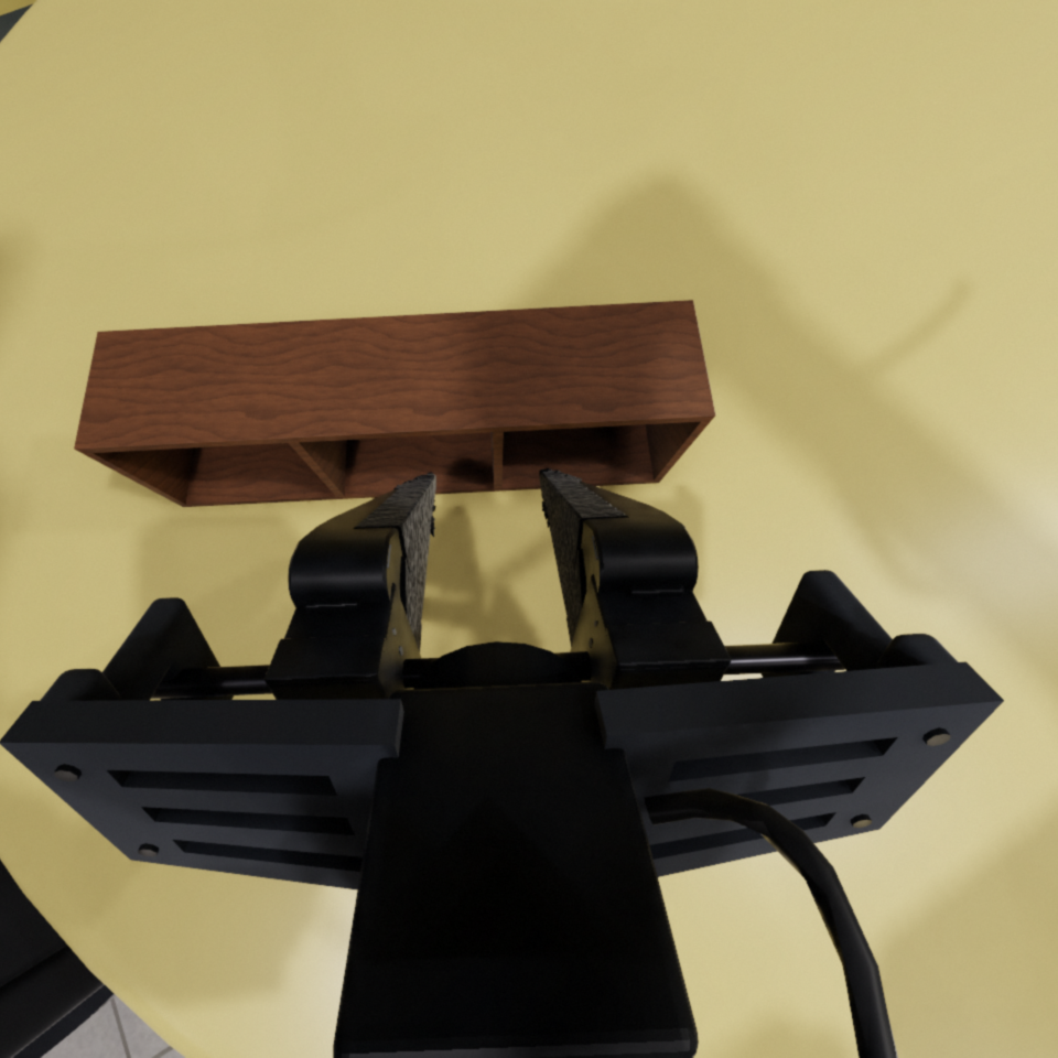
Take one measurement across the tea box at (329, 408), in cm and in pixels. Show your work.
Real size ≈ 24.0 cm
Edges: (79, 422), (710, 389)
Size in pixels = √((710 - 79)² + (422 - 389)²) = 632 px
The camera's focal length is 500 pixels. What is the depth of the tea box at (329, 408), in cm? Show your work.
Distance from the camera = focal length · real size / size in pixels = 500 · 24.0 / 632 = 19.0 cm
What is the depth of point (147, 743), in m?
0.070
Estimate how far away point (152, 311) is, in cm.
28.6
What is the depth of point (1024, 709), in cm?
21.8
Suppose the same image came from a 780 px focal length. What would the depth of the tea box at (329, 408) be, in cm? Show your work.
Distance from the camera = focal length · real size / size in pixels = 780 · 24.0 / 632 = 29.6 cm
